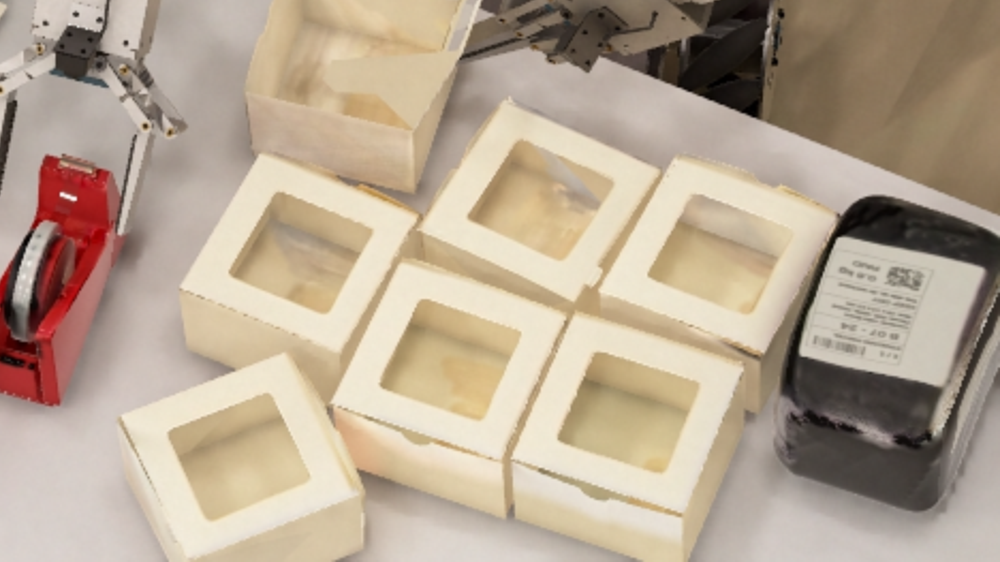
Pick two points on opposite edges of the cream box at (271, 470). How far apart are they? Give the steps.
Actual size ≈ 15.3 cm
Edge pixels: (147, 518), (344, 443)
Size in pixels = √((344 − 147)² + (518 − 443)²) = 211 px
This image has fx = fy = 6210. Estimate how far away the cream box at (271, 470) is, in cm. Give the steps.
Depth = focal length × actual size / size in pixels = 6210 × 15.3 / 211 = 450.3 cm
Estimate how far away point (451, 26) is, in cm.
458.2
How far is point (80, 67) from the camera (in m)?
4.423
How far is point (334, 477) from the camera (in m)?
4.377
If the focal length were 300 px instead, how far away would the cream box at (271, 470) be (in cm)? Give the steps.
Depth = focal length × actual size / size in pixels = 300 × 15.3 / 211 = 21.8 cm
